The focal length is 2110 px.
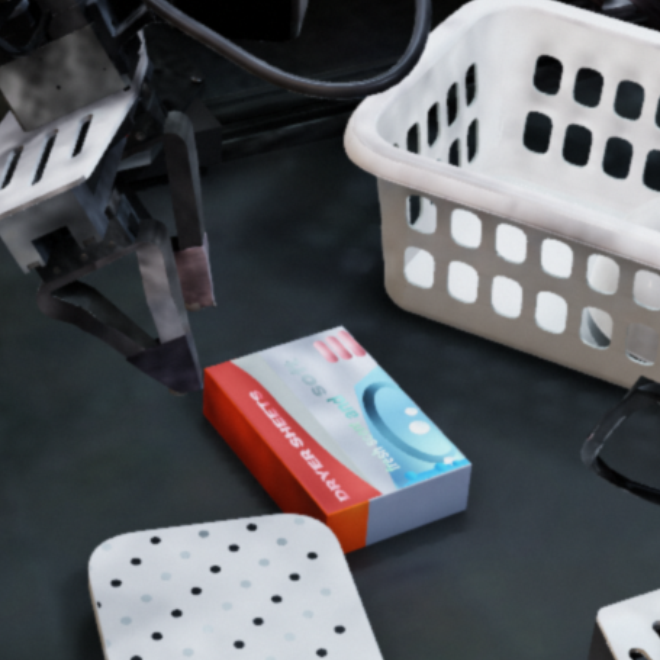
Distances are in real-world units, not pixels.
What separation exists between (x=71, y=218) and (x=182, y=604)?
22.6 centimetres

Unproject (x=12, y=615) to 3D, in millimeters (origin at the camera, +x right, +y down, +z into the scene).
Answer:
(-140, 126, 933)

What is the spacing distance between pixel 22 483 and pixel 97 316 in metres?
0.235

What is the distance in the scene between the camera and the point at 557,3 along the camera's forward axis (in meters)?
1.178

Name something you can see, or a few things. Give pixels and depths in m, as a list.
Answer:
- white plastic basket (538,222): 1.018 m

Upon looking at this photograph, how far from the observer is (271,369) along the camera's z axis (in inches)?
40.82

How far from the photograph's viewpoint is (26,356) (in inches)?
42.55

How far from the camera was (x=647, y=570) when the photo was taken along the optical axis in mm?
979

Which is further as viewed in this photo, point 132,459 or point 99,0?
point 132,459

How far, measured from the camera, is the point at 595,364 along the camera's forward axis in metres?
1.079

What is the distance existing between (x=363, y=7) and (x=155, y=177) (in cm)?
24.9

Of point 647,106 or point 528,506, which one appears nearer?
point 528,506

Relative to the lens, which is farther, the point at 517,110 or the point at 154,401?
the point at 517,110

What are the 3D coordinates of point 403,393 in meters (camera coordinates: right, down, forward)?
(0.036, 0.031, 1.027)

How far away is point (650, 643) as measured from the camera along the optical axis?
0.721 meters

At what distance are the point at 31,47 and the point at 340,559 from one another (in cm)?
28.8

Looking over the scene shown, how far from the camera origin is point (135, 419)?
1.045 m

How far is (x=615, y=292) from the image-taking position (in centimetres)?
104.2
